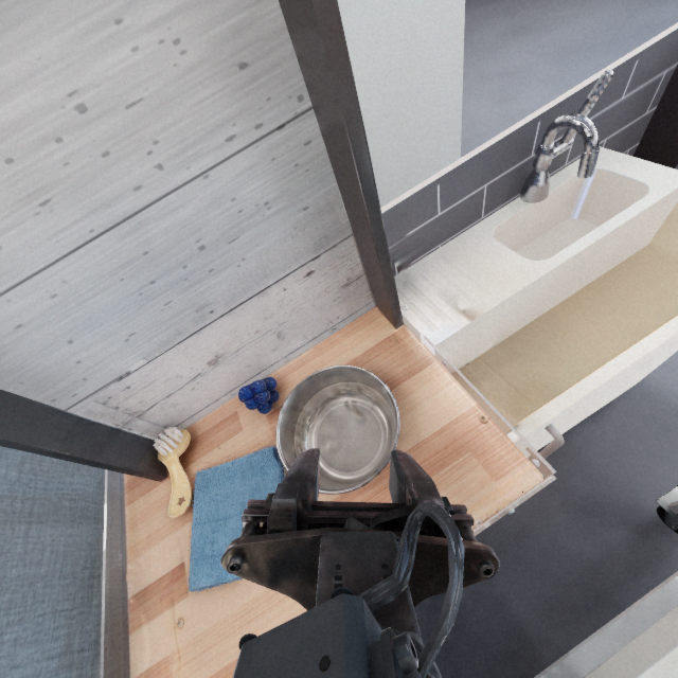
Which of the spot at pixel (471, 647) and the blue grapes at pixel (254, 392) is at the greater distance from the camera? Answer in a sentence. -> The spot at pixel (471, 647) lies farther out.
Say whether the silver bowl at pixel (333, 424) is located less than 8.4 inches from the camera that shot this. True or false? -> false
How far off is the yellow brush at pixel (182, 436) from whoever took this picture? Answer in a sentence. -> The camera is 14.2 inches from the yellow brush at pixel (182, 436).
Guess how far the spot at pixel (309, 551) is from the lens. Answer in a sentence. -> It's 4.4 inches away.
